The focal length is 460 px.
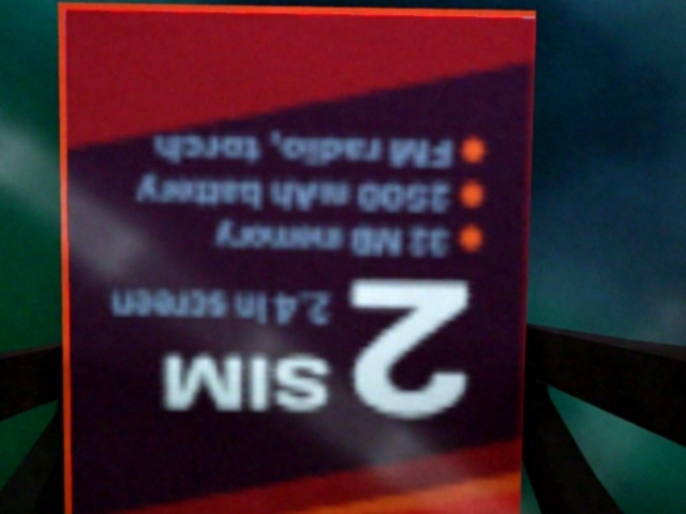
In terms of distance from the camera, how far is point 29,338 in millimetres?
134

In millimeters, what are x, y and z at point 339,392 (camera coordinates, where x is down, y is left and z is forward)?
(23, 1, 80)

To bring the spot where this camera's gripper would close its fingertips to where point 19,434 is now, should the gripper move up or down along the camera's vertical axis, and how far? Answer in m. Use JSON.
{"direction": "down", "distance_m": 0.029}

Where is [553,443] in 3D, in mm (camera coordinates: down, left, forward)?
(35, -39, 87)

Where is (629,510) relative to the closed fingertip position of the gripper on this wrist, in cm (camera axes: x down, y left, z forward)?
(5.2, -9.3, 2.8)

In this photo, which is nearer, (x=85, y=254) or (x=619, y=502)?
(x=85, y=254)

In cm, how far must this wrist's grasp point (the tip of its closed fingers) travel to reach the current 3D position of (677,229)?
11.1

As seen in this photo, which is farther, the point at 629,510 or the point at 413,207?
the point at 629,510

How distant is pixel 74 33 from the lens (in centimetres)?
7.7

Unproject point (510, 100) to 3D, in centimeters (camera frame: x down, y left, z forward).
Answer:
(-2.6, -2.8, 7.8)

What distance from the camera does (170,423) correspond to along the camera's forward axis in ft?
0.26

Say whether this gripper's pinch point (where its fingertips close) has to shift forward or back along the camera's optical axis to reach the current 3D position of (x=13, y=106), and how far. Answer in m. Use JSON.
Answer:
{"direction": "forward", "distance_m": 0.022}

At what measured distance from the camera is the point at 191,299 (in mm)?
80

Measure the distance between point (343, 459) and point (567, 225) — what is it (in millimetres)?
94

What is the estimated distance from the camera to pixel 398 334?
80 mm

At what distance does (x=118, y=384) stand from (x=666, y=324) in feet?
0.47

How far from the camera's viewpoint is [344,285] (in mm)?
80

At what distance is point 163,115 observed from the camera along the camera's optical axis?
7.8 cm

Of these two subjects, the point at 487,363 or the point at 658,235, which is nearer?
the point at 487,363

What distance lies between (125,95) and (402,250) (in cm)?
5.3

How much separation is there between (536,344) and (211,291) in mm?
60

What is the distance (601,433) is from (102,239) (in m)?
0.14

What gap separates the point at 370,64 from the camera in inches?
3.07

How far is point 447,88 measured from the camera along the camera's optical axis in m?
0.08
